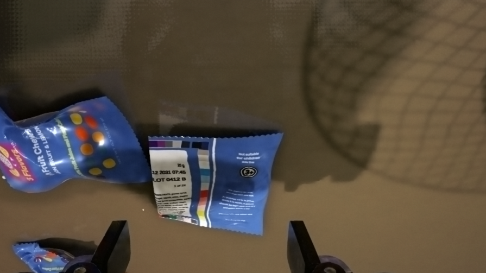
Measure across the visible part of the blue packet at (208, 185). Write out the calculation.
True size ~ 6.6 cm
Edge pixels: (153, 187), (269, 184)
Size in the image = sqrt((269 - 153)**2 + (187 - 184)**2) = 116 px
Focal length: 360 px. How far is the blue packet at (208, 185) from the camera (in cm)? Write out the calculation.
Depth = focal length * true size / size in the image = 360 * 6.6 / 116 = 20.5 cm
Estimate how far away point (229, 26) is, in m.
0.16
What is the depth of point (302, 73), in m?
0.17
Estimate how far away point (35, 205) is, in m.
0.24
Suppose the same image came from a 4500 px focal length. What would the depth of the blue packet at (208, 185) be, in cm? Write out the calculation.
Depth = focal length * true size / size in the image = 4500 * 6.6 / 116 = 256.0 cm
